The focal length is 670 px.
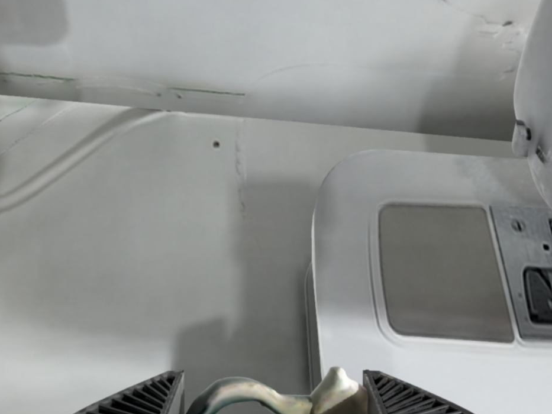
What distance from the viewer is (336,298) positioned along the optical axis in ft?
1.04

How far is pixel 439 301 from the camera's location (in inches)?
12.76

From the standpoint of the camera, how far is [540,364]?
0.31 metres

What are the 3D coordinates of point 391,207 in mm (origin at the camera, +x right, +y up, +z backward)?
(61, 0, -354)

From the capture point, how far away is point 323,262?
12.94 inches

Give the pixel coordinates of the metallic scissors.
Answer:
(349,407)

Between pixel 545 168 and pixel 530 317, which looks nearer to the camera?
pixel 545 168

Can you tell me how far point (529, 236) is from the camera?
35.4 centimetres

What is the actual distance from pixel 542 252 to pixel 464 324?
6.6 centimetres

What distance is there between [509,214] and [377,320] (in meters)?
0.10

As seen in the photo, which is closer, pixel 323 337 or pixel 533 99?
pixel 533 99

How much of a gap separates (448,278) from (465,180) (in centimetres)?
6.8

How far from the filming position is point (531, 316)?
1.069 ft

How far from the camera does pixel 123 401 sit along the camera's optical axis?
16.7 centimetres

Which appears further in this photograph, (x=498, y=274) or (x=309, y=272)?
(x=309, y=272)

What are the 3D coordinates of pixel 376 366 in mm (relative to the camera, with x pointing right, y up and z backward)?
(45, -72, -300)

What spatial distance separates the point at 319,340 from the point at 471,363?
0.07m

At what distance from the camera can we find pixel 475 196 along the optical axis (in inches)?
14.44
